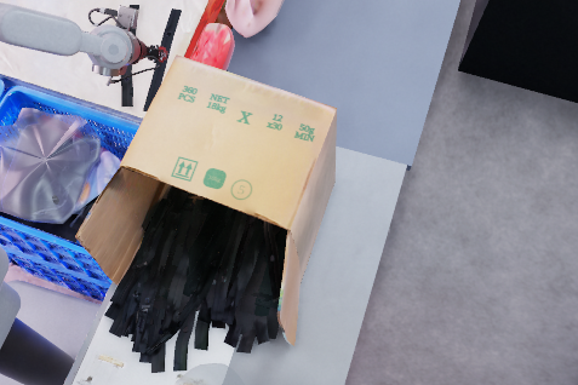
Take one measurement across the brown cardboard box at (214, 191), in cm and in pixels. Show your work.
True span ≈ 45.6 cm
Opposite edges: (122, 160), (319, 228)
Span in the image = sqrt((319 - 122)^2 + (228 - 160)^2) = 208 px
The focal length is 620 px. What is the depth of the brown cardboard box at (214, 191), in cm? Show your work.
Distance from the camera = focal length * true span / span in the image = 620 * 45.6 / 208 = 135.9 cm
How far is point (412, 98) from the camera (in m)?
1.68
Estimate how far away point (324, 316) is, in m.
1.43
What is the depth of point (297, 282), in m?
1.35
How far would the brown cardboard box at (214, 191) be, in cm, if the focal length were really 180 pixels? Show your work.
Distance from the camera = focal length * true span / span in the image = 180 * 45.6 / 208 = 39.5 cm
